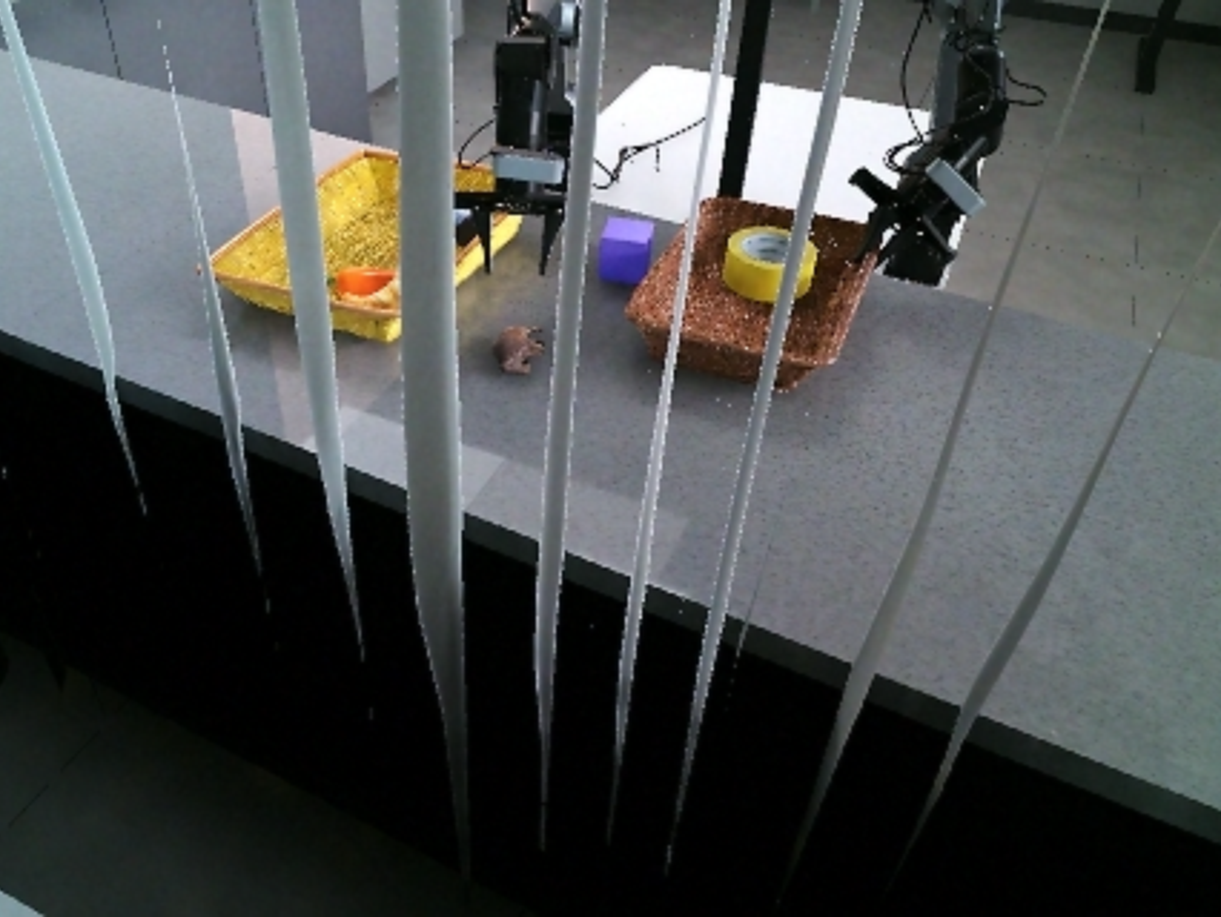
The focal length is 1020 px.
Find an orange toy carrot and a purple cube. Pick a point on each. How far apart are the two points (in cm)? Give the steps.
Orange toy carrot: pixel (362, 279), depth ≈ 123.5 cm
Purple cube: pixel (614, 265), depth ≈ 130.7 cm
Gap in the image plane ≈ 31.3 cm
Depth gap = 130.7 - 123.5 = 7.2 cm
Total distance = √(gap in the image plane² + depth gap²) = √(31.3² + 7.2²) = 32.1 cm
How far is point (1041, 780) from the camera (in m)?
0.889
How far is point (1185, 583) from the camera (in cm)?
93.2
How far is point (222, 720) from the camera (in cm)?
166.2
